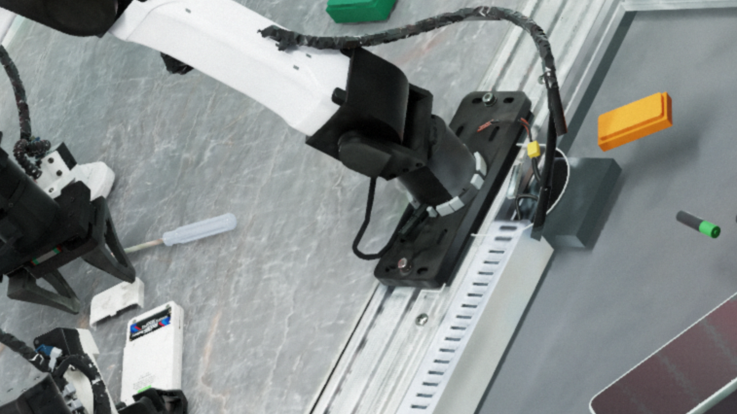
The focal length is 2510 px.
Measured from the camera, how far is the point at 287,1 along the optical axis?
2.49m

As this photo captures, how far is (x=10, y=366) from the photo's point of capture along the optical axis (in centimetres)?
235.2

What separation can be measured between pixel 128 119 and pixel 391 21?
0.31 meters

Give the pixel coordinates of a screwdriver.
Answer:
(221, 224)

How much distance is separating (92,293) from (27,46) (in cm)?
45.3

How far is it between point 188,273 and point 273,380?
0.20m

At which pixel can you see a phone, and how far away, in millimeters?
[691, 374], 1849 millimeters

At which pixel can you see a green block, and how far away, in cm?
(368, 1), 235.6 cm

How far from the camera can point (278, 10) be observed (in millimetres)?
2484

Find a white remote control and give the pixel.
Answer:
(150,363)

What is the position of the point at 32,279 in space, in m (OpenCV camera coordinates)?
(-0.302, 0.065, 2.251)

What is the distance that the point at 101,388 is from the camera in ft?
6.61

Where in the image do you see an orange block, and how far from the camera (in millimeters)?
(642, 123), 2051 millimeters

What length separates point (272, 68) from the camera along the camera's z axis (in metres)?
2.02

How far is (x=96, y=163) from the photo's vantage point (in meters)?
2.45

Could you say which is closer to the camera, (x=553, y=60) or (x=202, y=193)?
(x=553, y=60)

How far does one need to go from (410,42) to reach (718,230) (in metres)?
0.49

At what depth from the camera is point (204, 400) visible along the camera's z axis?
2.16 m

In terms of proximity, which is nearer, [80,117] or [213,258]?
[213,258]

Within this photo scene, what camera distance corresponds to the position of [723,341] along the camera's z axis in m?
1.85

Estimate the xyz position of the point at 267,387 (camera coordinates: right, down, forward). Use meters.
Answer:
(-0.086, 0.153, 2.127)

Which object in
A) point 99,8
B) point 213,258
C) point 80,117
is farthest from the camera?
point 80,117
